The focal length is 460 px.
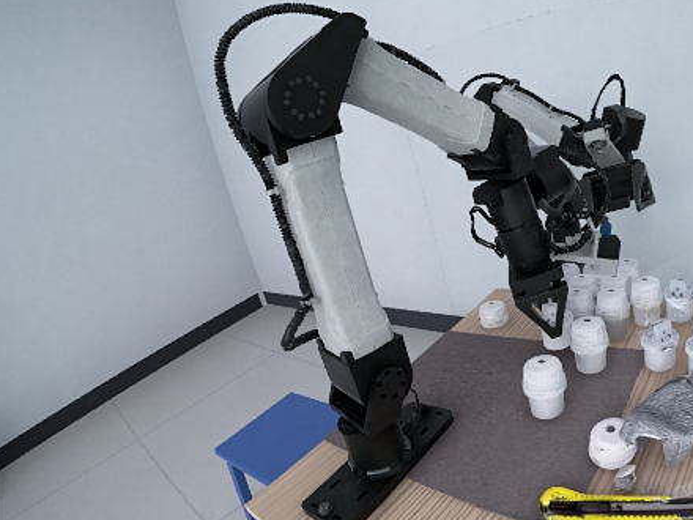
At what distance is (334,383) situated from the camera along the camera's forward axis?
46.7cm

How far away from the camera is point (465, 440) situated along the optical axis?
47.6cm

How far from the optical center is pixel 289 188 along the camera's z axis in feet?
1.247

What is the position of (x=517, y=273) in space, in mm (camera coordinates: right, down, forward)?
(206, 15, 534)

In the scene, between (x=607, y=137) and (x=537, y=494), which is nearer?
(x=537, y=494)

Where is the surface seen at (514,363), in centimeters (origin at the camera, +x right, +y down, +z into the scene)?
(22.6, 14.0, 58.9)

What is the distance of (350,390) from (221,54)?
31.8 cm

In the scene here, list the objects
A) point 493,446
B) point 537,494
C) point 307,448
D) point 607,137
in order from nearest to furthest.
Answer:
point 537,494 → point 493,446 → point 607,137 → point 307,448

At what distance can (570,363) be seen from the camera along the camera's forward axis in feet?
1.773

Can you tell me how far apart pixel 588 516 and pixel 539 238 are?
0.319m

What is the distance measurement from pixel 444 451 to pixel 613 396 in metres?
0.204

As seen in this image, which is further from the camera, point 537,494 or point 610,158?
point 610,158

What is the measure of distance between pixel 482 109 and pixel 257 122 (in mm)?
236

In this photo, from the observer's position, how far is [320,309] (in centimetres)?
42.2

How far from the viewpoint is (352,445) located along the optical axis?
0.441 metres

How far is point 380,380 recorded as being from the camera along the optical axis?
0.414m

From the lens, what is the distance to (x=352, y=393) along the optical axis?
16.93 inches

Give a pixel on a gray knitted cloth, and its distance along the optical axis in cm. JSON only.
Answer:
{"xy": [692, 405], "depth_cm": 33.8}
